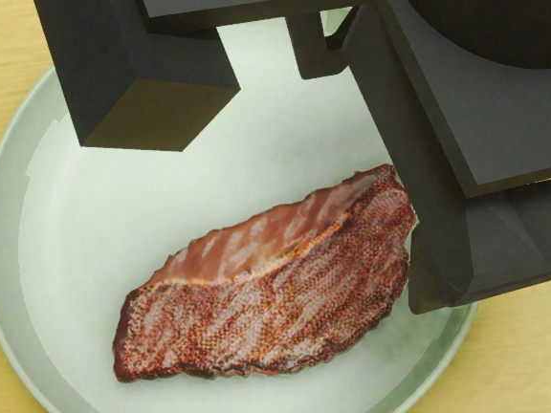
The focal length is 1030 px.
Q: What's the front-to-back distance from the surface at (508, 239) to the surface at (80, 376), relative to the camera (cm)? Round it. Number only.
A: 20
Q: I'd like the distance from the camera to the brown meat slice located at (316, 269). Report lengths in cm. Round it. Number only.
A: 42
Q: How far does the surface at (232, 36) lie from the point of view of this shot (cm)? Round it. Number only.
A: 46
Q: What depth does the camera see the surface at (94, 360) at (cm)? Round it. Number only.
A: 43
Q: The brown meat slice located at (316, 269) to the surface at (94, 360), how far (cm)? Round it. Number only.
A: 10
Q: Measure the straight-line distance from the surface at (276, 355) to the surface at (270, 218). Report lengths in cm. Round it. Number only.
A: 6
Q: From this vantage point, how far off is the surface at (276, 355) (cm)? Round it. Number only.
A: 41
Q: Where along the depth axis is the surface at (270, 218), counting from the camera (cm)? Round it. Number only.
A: 42
